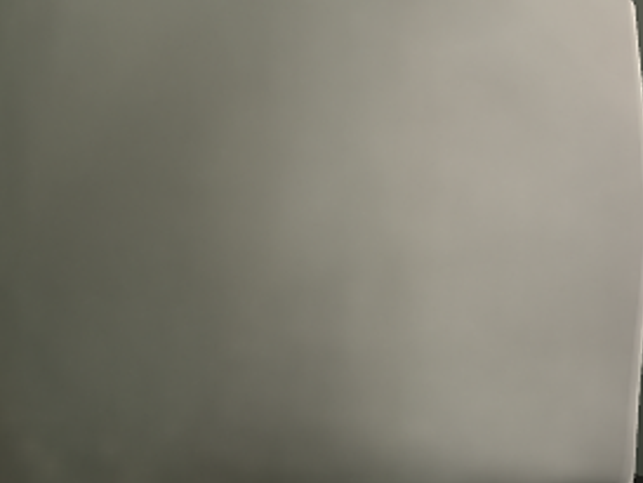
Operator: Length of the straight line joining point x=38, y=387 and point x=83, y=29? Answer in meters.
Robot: approx. 0.045m
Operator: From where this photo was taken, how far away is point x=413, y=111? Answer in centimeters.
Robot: approx. 14.8cm
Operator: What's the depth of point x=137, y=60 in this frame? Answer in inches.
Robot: approx. 6.2in
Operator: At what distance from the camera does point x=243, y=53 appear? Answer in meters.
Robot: approx. 0.154m
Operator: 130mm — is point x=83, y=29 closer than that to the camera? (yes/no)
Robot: no
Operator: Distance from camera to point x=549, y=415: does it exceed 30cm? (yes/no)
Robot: no
